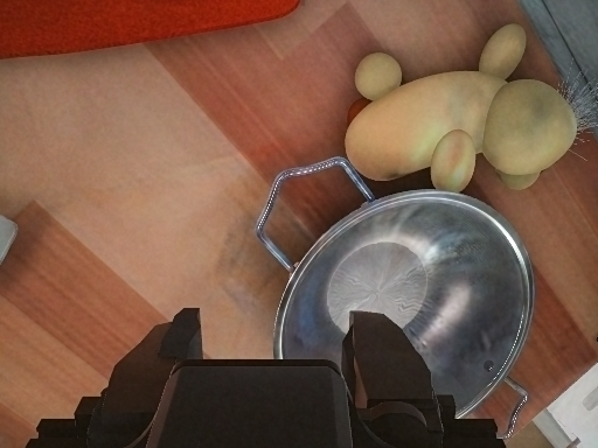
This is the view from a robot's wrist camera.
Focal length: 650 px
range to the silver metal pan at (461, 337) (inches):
10.0
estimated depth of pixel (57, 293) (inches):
8.4
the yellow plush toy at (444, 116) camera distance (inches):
8.3
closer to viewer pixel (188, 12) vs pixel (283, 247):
pixel (188, 12)
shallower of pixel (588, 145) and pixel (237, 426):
pixel (237, 426)
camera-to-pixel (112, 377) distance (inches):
5.4
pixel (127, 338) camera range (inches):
8.9
